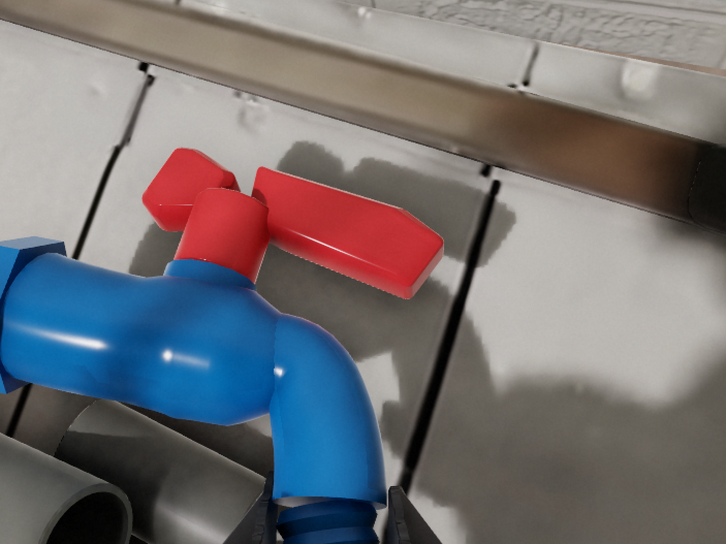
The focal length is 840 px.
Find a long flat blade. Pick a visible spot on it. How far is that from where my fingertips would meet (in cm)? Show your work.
Where the fingertips would meet: at (331, 490), depth ≈ 14.2 cm
Long flat blade: at (80, 0), depth ≈ 21.1 cm
Ahead = object depth - fingertip depth = 21.1 - 14.2 = 6.9 cm
Right of the fingertips ≈ -6.4 cm
Down from the fingertips ≈ -10.6 cm
Total distance = sqrt(ahead^2 + right^2 + down^2) = sqrt(6.9^2 + (-6.4)^2 + (-10.6)^2) = 14.2 cm
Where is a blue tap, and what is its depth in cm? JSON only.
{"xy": [101, 329], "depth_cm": 13.5}
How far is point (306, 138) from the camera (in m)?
0.195
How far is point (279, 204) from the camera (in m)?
0.150
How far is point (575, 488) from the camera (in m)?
0.169
